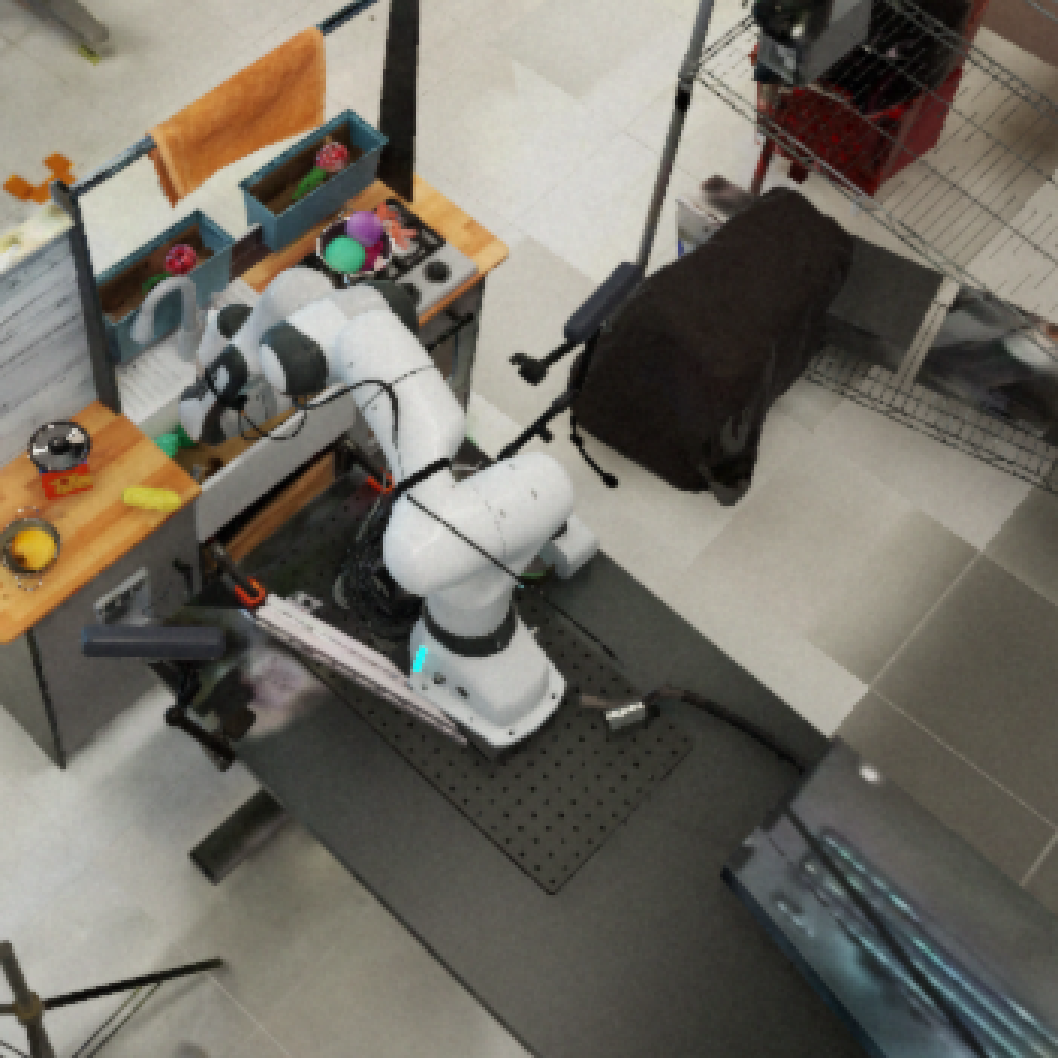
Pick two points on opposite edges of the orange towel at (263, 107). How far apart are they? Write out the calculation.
Physical size ~ 30.7 cm
Opposite edges: (157, 176), (324, 69)
Size in pixels = sqrt((324 - 157)**2 + (176 - 69)**2) = 198 px
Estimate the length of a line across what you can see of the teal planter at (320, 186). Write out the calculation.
Physical size ~ 13.6 cm
Opposite edges: (292, 148), (337, 210)
Size in pixels = sqrt((337 - 292)**2 + (210 - 148)**2) = 77 px
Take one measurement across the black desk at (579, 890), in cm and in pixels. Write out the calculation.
Physical size ~ 60.1 cm
Opposite edges: (477, 1000), (768, 688)
Size in pixels = sqrt((768 - 477)**2 + (1000 - 688)**2) = 427 px
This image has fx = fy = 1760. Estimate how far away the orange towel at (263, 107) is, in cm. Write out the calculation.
Depth = focal length * physical size / size in pixels = 1760 * 30.7 / 198 = 272.9 cm
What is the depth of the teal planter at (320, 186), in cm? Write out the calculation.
Depth = focal length * physical size / size in pixels = 1760 * 13.6 / 77 = 310.9 cm
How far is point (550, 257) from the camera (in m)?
3.840
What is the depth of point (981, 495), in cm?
352.5
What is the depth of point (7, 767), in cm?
310.2
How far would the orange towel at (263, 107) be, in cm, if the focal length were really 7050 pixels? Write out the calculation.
Depth = focal length * physical size / size in pixels = 7050 * 30.7 / 198 = 1093.1 cm
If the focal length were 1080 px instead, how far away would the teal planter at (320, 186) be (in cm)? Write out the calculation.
Depth = focal length * physical size / size in pixels = 1080 * 13.6 / 77 = 190.8 cm
